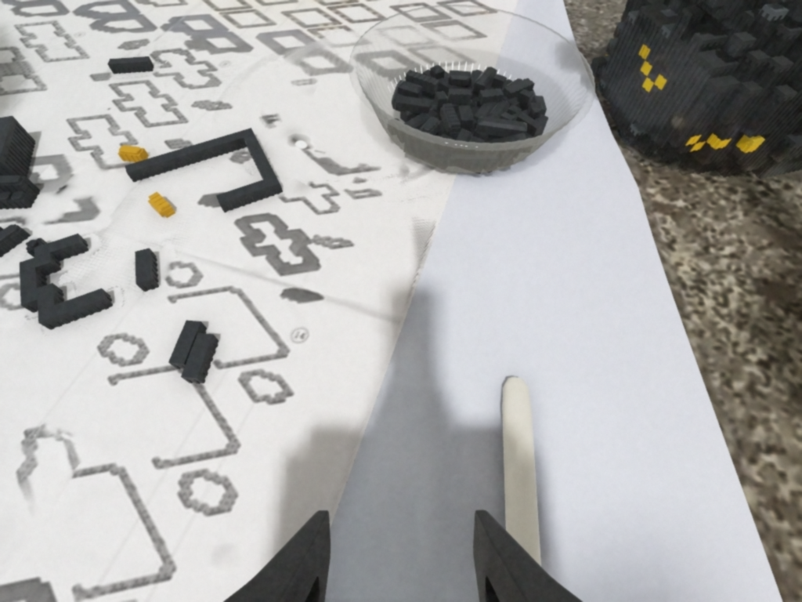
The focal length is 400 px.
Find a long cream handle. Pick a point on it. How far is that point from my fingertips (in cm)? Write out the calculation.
Where the fingertips would meet: pixel (402, 529), depth ≈ 10.8 cm
Long cream handle: pixel (524, 494), depth ≈ 15.4 cm
Forward = object depth − fingertip depth = 15.4 − 10.8 = 4.6 cm
Right of the fingertips ≈ 4.7 cm
Down from the fingertips ≈ 1.2 cm
Straight-line distance = √(forward² + right² + down²) = √(4.6² + 4.7² + 1.2²) = 6.7 cm
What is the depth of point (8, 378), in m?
0.185
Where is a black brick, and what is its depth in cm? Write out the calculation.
Location: (412, 106)
Edges: (394, 102), (429, 107)
Apparent span = √((429 − 394)² + (107 − 102)²) = 35 px
Physical span ≈ 2.3 cm
Depth = focal length × physical span / apparent span = 400 × 2.3 / 35 = 26.3 cm
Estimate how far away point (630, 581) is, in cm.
14.8
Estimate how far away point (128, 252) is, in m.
0.223
